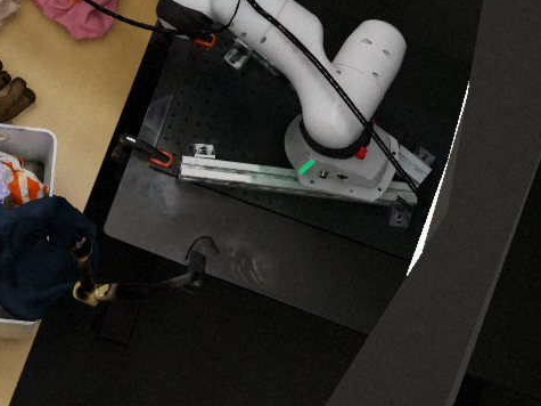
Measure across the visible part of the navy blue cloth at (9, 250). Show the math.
True span ≈ 21.9 cm
Edge pixels: (3, 204), (18, 319)
Apparent span = √((18 - 3)² + (319 - 204)²) = 116 px
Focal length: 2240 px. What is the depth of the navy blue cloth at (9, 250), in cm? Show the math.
Distance from the camera = focal length · true span / apparent span = 2240 · 21.9 / 116 = 422.9 cm
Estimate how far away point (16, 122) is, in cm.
438.8
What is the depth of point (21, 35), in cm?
445.0
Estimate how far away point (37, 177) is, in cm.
435.3
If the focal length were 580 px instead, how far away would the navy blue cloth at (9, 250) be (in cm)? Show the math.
Distance from the camera = focal length · true span / apparent span = 580 · 21.9 / 116 = 109.5 cm
